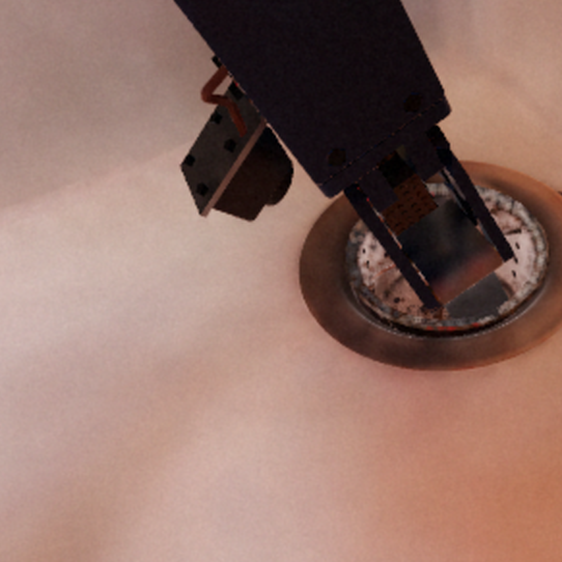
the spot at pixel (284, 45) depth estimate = 15.2 centimetres
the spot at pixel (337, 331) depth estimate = 25.8 centimetres
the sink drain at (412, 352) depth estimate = 24.3 centimetres
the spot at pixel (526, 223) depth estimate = 27.5 centimetres
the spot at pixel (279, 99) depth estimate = 16.0 centimetres
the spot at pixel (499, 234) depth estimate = 20.5 centimetres
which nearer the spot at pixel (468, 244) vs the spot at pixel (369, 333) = the spot at pixel (468, 244)
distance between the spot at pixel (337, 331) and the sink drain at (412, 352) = 2.9 centimetres
